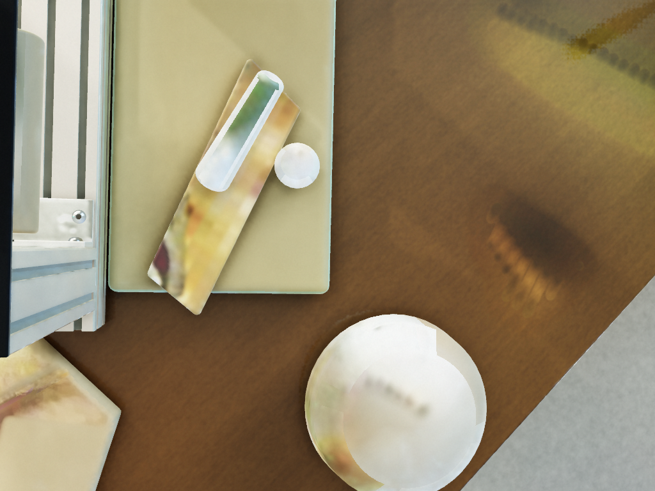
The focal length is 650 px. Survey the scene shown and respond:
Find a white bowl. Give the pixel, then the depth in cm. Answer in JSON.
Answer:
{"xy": [375, 394], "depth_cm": 52.5}

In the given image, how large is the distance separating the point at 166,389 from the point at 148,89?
0.855ft

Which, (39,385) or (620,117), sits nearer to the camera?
(39,385)

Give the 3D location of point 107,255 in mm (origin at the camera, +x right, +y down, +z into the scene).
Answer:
(-193, 9, 565)

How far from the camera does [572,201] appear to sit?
639 mm

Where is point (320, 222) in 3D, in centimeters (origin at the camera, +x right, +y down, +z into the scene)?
(-0.6, -2.0, 56.2)

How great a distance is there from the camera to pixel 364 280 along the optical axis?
604 mm

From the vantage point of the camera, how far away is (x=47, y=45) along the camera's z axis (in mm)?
511

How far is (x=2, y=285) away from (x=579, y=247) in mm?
526

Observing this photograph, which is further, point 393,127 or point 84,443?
point 393,127

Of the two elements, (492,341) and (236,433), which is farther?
(492,341)

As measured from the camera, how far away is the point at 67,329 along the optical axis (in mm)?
512

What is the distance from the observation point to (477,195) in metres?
0.62

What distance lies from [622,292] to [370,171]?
0.935ft

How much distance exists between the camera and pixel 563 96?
2.091 feet

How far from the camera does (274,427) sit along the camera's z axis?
590mm

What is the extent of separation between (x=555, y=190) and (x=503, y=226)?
65 millimetres

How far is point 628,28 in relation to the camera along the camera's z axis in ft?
2.13
